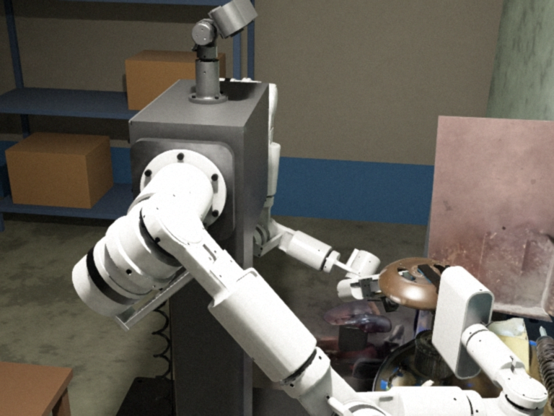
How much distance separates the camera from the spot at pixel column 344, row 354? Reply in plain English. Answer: Approximately 2.23 meters.
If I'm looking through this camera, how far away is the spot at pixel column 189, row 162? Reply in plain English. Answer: Approximately 0.92 meters.
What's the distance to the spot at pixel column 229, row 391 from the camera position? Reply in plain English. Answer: Depth: 1.24 meters.
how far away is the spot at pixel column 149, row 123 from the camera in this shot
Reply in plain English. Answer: It's roughly 0.95 meters from the lens.
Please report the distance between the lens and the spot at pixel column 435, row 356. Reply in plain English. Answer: Close to 1.41 meters.
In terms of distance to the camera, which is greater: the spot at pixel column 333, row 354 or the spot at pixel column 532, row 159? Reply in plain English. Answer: The spot at pixel column 333, row 354.
